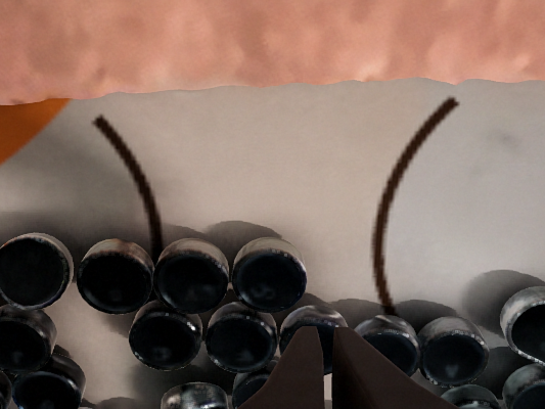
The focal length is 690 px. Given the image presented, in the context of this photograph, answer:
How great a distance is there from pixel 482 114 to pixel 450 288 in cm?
4.4

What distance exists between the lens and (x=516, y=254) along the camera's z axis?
0.16 meters

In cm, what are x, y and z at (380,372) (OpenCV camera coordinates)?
(1.4, 2.2, 9.1)

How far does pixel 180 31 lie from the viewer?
0.14m

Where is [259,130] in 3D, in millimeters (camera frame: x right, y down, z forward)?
(-3, -16, 148)

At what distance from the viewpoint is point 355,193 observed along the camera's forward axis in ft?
0.51

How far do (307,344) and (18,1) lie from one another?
8.6 cm

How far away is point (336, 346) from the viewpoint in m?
0.11

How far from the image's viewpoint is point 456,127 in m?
0.15

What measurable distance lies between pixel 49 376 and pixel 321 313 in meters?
0.07

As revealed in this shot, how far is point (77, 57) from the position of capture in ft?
0.46

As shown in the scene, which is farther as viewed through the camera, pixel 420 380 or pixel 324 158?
pixel 420 380

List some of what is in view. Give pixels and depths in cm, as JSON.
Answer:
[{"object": "keycap", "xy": [461, 352], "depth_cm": 16.1}]

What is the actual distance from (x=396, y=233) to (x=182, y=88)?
5.8 centimetres

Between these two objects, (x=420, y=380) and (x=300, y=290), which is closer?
(x=300, y=290)

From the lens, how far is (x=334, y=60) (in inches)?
5.50

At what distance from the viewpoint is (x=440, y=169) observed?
15.2 cm
